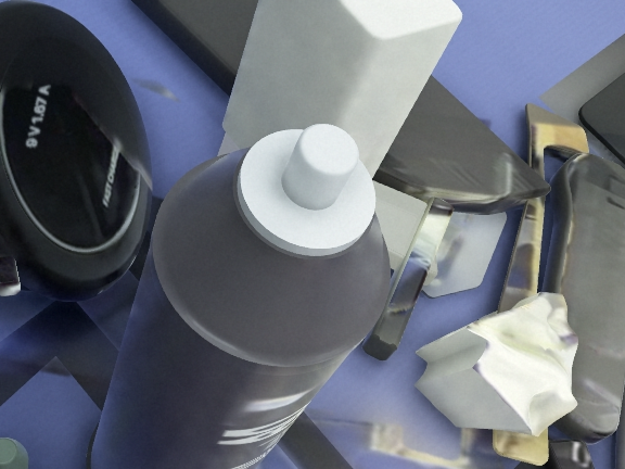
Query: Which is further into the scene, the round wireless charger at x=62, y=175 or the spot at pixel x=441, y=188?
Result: spot at pixel x=441, y=188
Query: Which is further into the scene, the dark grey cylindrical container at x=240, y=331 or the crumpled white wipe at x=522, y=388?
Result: crumpled white wipe
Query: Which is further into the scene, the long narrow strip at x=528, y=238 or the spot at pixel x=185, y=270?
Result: long narrow strip at x=528, y=238
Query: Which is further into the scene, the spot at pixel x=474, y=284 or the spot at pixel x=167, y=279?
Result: spot at pixel x=474, y=284
